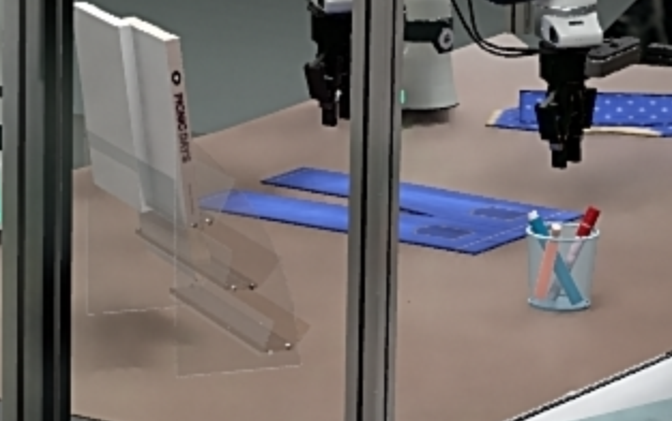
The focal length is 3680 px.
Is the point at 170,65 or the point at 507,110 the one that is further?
the point at 507,110

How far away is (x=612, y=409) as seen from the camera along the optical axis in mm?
4268

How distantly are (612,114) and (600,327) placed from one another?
1.27 m

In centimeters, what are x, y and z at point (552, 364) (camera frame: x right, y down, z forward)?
(26.2, 18.6, 444.8)

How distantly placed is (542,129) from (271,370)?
36.48 inches

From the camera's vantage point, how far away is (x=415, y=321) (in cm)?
463.1

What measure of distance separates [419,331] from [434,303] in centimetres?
14.6

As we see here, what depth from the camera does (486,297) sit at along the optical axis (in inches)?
187.45

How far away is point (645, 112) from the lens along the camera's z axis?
5.86m

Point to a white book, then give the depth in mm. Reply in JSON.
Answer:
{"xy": [110, 119], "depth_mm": 4460}

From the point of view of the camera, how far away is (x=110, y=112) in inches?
175.38

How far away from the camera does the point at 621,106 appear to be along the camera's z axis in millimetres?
5869

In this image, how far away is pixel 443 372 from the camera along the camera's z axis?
4395 mm

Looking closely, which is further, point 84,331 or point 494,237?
point 494,237

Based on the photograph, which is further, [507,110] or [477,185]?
[507,110]

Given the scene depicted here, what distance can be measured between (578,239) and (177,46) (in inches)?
26.35

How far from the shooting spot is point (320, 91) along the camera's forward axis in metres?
5.38

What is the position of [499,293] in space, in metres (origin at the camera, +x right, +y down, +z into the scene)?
(0.212, 0.108, 4.786)
